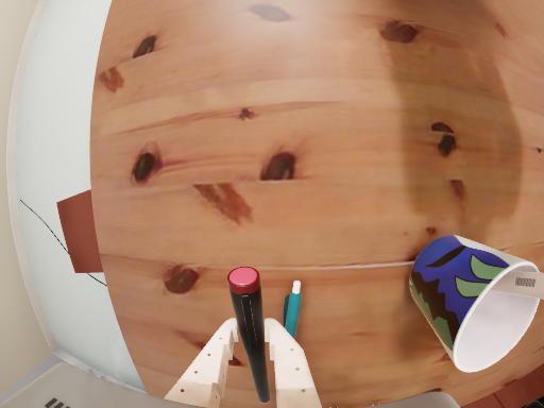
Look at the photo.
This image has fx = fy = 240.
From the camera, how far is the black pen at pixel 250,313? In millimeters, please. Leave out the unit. 92
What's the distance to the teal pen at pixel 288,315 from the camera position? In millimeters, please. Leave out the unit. 198
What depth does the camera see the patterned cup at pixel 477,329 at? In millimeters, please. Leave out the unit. 125
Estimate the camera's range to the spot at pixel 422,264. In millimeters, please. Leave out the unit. 163
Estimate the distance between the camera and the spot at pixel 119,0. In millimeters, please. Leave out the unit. 181
